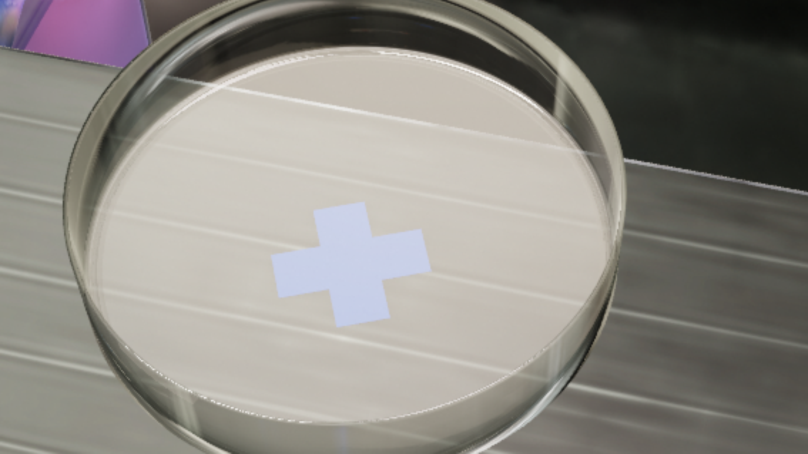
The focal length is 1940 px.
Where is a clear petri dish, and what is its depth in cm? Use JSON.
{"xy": [332, 235], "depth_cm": 32.6}
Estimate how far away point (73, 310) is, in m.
0.319
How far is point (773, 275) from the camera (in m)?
0.323
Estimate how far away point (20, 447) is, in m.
0.304
